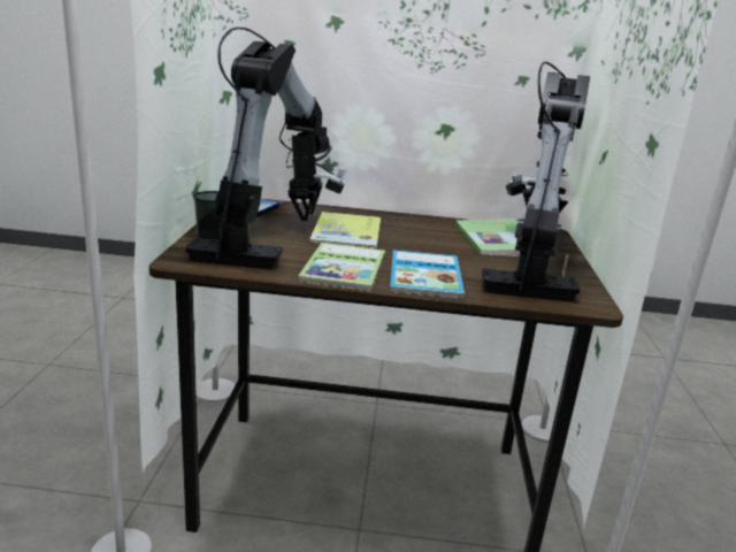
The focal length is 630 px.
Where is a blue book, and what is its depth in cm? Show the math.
Position in the image: (404, 276)
Endpoints: (391, 270), (461, 277)
Size in the image = sqrt((461 - 391)^2 + (277 - 270)^2) = 70 px
Actual size: about 15.2 cm
Depth = focal length * actual size / size in the image = 630 * 15.2 / 70 = 136.8 cm
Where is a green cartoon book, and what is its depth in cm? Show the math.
Position in the image: (334, 258)
Endpoints: (308, 261), (378, 270)
Size in the image = sqrt((378 - 308)^2 + (270 - 261)^2) = 71 px
Actual size: about 15.5 cm
Depth = focal length * actual size / size in the image = 630 * 15.5 / 71 = 137.5 cm
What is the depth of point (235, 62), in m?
1.30
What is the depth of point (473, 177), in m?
1.74
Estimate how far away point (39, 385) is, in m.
2.16
